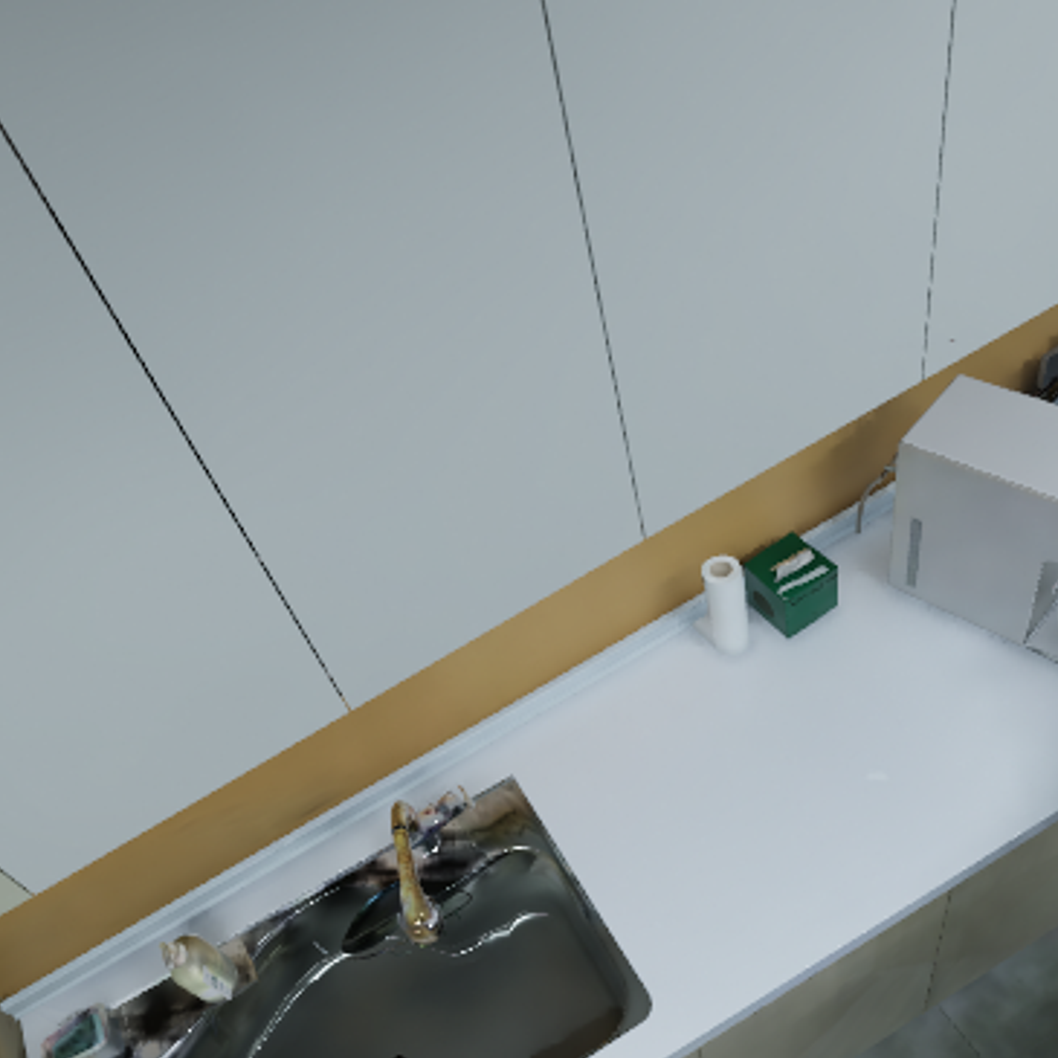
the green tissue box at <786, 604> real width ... 0.16 m
